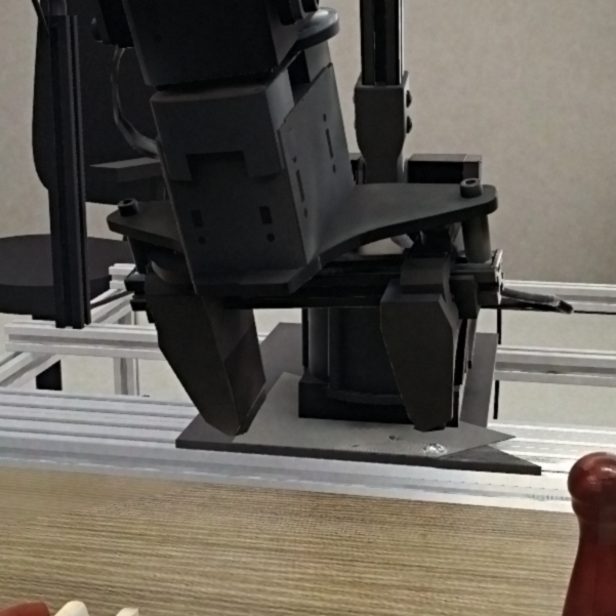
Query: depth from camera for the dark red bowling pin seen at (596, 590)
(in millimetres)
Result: 293
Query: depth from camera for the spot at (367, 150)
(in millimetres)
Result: 575
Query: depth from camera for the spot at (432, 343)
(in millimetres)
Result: 269
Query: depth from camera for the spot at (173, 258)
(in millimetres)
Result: 282
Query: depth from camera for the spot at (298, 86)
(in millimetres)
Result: 252
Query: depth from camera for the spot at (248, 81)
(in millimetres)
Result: 232
